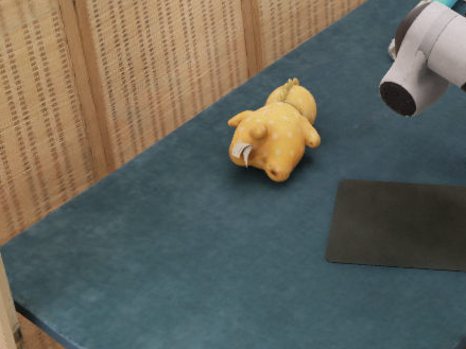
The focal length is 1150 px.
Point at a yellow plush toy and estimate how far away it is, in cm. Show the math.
Location: (290, 110)
Edge pixels: (259, 109), (296, 164)
Span in pixels = sqrt((296 - 259)^2 + (164 - 109)^2) = 66 px
True span: about 11.7 cm
Distance = focal length * true span / span in pixels = 1150 * 11.7 / 66 = 203.9 cm
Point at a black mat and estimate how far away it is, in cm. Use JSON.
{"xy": [434, 210], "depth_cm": 188.5}
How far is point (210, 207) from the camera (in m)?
1.93
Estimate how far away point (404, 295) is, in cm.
173.1
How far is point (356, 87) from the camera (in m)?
2.20
